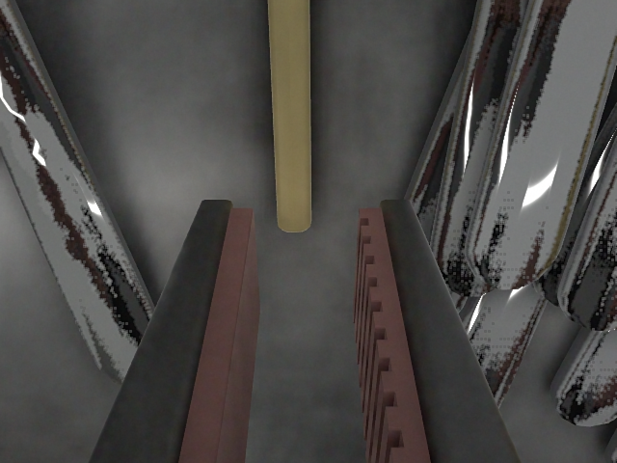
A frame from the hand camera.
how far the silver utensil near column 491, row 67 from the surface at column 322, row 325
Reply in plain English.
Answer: Somewhere around 65 millimetres.
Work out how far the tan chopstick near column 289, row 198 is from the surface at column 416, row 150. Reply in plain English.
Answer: 24 millimetres or so.
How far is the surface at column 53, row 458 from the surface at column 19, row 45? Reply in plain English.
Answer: Straight line: 110 millimetres.
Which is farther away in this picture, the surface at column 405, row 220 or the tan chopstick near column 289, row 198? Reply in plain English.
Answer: Probably the tan chopstick near column 289, row 198.
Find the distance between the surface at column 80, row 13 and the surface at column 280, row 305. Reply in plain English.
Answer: 65 millimetres
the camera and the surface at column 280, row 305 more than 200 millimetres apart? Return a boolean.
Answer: false
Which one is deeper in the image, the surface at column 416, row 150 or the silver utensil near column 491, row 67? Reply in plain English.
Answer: The surface at column 416, row 150 sits farther back.
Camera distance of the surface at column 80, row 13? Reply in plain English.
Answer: Roughly 88 millimetres from the viewpoint.
